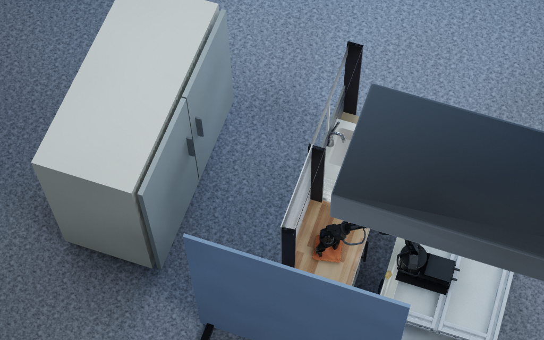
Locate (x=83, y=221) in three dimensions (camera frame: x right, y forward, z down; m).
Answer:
(-0.753, 4.277, 0.207)

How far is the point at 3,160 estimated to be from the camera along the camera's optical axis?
4777mm

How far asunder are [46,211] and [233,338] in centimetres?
100.7

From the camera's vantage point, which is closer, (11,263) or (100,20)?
(11,263)

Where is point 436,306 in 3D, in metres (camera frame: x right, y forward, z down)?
(0.591, 3.853, 0.492)

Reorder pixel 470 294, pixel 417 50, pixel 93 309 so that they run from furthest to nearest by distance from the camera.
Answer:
pixel 417 50 > pixel 93 309 > pixel 470 294

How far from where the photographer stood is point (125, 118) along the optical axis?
4028 mm

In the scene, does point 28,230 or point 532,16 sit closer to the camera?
point 28,230

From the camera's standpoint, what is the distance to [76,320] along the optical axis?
4409 mm

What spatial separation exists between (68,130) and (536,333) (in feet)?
6.675

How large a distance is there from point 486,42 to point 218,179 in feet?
4.724

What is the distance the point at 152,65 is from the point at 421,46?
4.851ft

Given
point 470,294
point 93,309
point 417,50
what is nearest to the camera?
point 470,294

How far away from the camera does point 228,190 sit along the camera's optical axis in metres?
4.688

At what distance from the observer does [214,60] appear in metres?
4.329

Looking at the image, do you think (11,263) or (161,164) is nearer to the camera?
(161,164)

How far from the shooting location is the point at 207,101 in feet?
14.463

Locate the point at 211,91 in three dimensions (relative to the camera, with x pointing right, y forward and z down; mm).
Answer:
(-249, 4420, -325)

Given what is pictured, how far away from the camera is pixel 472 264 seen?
3971 millimetres

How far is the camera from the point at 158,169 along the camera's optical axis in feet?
13.083

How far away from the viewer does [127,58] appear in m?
4.158

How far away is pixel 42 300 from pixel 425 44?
210.5cm

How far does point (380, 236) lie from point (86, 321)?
1.280m
